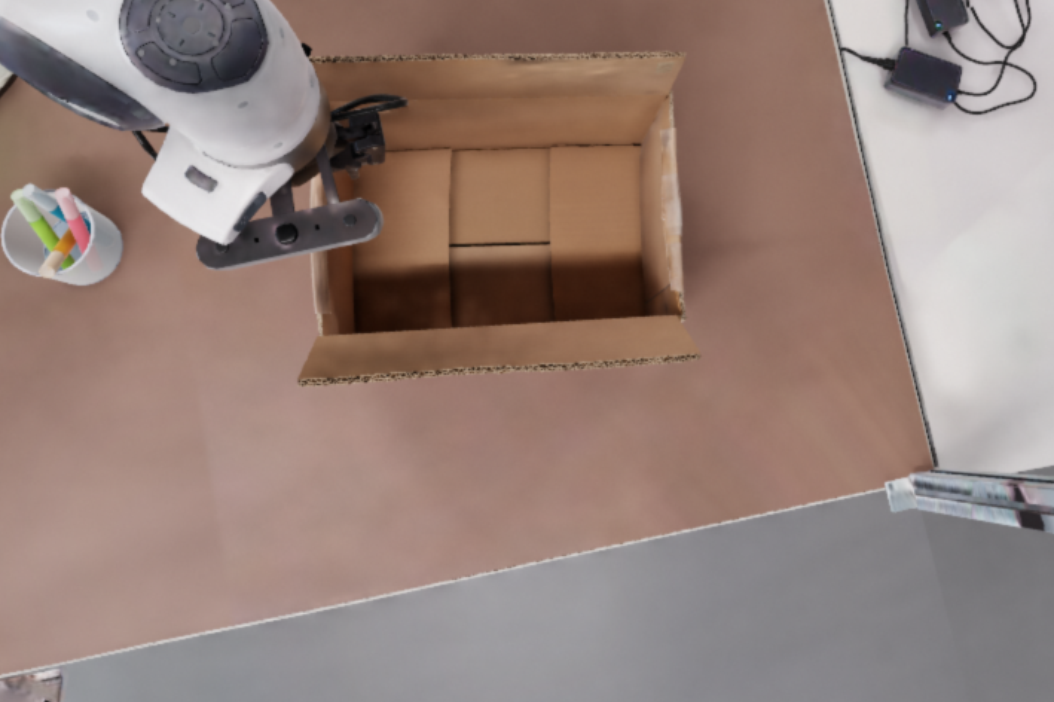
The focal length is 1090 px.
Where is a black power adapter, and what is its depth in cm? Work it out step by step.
Position in the image: (912, 64)
Edges: (893, 67), (958, 90)
Apparent size = √((958 - 893)² + (90 - 67)²) = 69 px
Physical size ≈ 8.3 cm
Depth = focal length · physical size / apparent size = 1090 · 8.3 / 69 = 131.1 cm
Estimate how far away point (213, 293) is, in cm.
120.2
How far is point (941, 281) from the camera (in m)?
1.296
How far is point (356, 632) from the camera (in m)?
1.840
